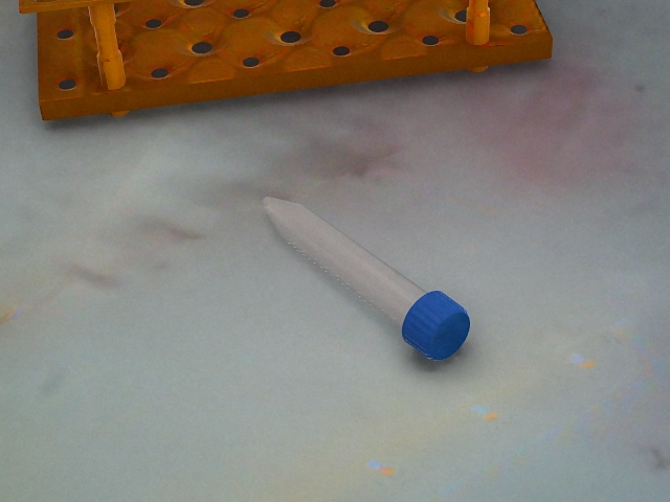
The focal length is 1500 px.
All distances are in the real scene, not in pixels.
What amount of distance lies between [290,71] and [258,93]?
17 millimetres

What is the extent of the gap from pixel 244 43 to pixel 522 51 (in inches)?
4.64

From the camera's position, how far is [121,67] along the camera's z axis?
0.612m

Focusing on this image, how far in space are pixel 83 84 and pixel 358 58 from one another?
4.51 inches

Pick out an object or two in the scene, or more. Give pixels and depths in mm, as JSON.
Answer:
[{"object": "blue capped test tube", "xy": [377, 284], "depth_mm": 521}]

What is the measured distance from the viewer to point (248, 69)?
0.622 meters

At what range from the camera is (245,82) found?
62.0 centimetres

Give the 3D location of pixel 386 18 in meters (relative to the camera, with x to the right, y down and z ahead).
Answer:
(0.023, -0.101, 0.652)

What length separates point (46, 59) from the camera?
0.633 m

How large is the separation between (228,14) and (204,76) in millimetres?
47

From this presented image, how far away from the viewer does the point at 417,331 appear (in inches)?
19.82

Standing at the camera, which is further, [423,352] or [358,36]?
[358,36]

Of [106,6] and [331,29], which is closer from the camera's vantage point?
[106,6]

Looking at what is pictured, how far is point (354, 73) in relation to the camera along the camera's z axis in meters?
0.625

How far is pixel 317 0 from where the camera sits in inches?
25.99

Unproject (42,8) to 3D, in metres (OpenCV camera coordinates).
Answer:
(-0.114, -0.094, 0.582)

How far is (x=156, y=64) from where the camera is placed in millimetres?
628

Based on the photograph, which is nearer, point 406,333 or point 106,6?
point 406,333
